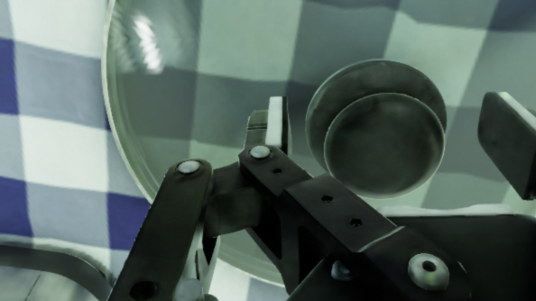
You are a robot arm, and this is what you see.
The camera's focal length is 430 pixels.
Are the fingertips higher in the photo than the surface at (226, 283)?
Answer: Yes.
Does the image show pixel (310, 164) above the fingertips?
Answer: No.
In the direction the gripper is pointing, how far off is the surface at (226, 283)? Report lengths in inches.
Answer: ~1.6 in.
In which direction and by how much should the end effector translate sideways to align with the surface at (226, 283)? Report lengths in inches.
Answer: Left by 2.9 in.
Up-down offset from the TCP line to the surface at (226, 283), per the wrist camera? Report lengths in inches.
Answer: Down by 5.6 in.
